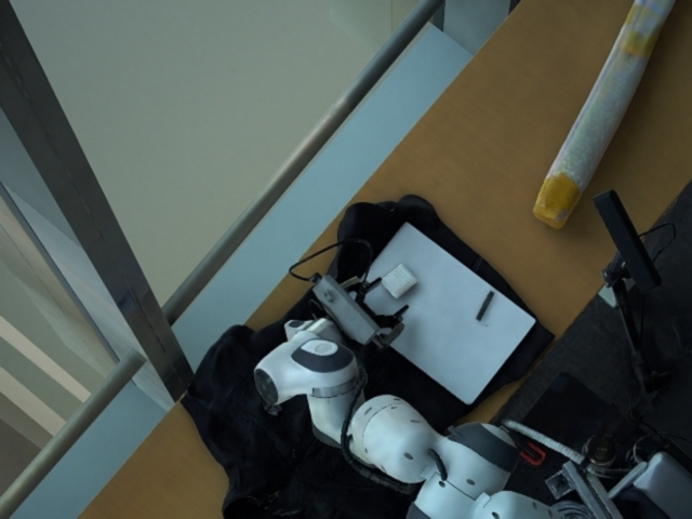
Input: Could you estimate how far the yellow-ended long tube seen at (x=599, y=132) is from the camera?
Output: 4.37 m
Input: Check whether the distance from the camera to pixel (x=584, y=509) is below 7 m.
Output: Yes
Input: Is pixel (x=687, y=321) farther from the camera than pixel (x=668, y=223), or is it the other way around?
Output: Pixel (x=687, y=321)
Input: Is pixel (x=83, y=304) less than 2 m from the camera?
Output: No
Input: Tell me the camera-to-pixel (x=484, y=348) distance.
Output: 4.35 m
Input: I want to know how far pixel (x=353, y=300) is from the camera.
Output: 4.18 m
